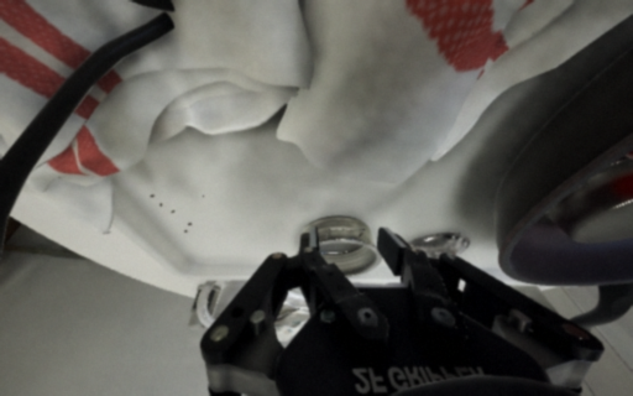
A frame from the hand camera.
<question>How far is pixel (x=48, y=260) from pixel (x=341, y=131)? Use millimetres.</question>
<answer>Around 1086 mm.</answer>
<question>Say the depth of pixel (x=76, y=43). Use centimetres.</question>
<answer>That's 6.8 cm.</answer>
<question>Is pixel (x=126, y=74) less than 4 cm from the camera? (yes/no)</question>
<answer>no</answer>
